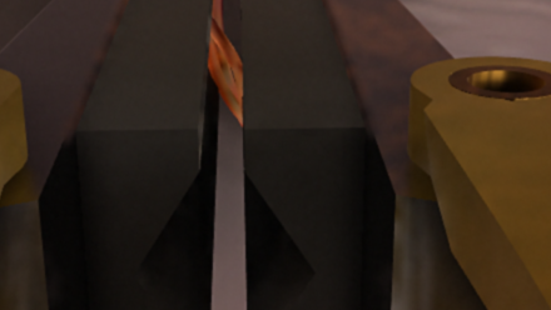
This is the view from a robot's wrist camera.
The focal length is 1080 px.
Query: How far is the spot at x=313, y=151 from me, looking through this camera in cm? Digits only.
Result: 6.7
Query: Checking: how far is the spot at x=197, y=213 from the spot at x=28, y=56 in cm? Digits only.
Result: 2.1
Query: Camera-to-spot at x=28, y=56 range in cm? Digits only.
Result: 7.9
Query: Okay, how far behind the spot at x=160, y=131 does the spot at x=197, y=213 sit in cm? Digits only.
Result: 2.6
